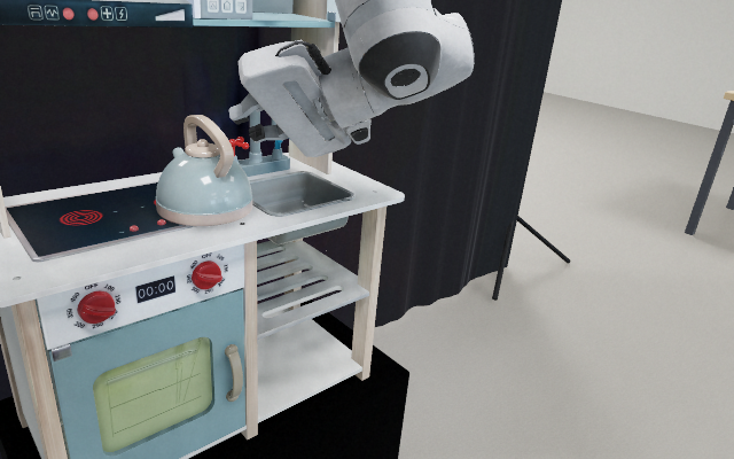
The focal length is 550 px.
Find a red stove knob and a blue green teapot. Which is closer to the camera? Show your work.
Red stove knob: at (96, 309), depth ≈ 62.0 cm
Blue green teapot: at (223, 202), depth ≈ 72.6 cm
Comparison: 62.0 < 72.6
Closer: red stove knob
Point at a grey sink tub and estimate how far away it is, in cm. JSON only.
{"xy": [276, 194], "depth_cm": 94.0}
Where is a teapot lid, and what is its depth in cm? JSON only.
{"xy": [197, 148], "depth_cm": 73.4}
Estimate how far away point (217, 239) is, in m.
0.706
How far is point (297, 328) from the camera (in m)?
1.123
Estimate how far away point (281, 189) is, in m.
0.944
